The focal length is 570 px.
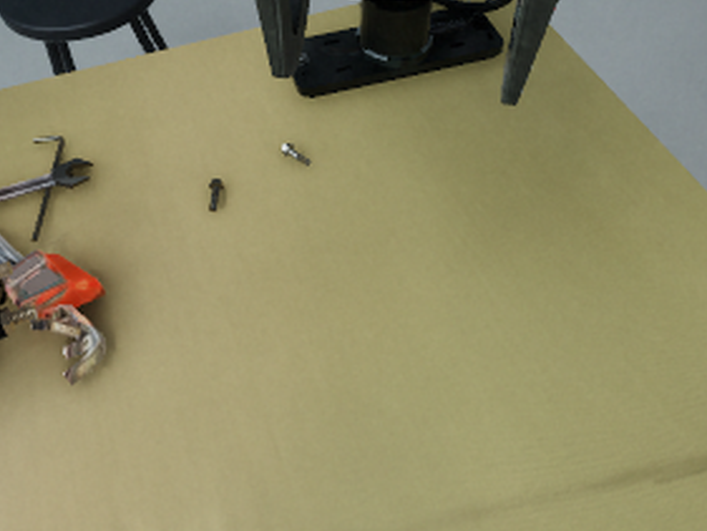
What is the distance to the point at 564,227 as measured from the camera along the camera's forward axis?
0.428m

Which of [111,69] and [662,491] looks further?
[111,69]

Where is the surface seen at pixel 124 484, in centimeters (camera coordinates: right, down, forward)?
(-12.9, 11.6, 34.8)

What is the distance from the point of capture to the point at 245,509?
0.343 meters

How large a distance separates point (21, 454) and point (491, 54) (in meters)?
0.467

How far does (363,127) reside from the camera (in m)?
0.477

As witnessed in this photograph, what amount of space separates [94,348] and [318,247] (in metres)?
0.158

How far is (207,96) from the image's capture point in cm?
49.5

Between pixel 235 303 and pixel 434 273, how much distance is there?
0.454 ft

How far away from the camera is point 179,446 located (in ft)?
1.173

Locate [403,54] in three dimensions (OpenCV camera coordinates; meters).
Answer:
(0.044, -0.190, 0.482)

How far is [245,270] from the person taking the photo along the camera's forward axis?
412 mm

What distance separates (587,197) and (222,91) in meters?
0.321

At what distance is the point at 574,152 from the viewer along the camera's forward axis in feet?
1.516

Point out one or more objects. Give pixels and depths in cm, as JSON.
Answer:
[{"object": "silver combination wrench", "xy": [69, 167], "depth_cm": 44.4}]

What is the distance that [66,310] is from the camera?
0.375 metres

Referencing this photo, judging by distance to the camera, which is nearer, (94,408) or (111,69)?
(94,408)
